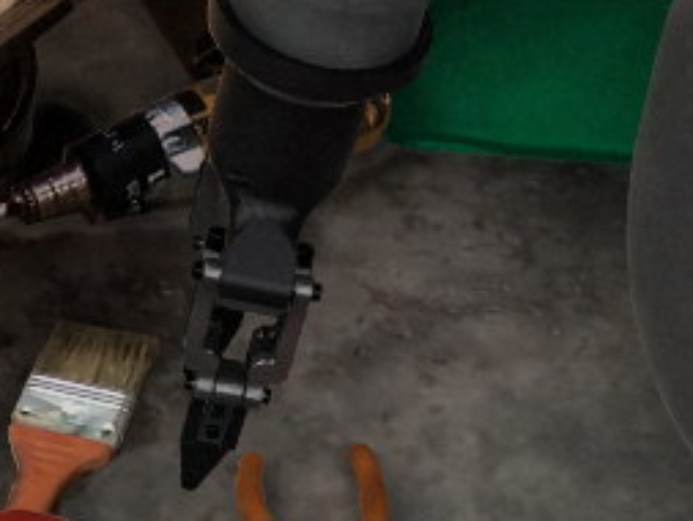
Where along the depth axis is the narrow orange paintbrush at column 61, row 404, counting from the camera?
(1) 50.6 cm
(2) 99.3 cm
2
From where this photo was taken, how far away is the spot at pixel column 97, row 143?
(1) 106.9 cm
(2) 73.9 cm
1
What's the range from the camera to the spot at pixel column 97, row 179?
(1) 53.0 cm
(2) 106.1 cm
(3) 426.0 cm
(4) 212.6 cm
2
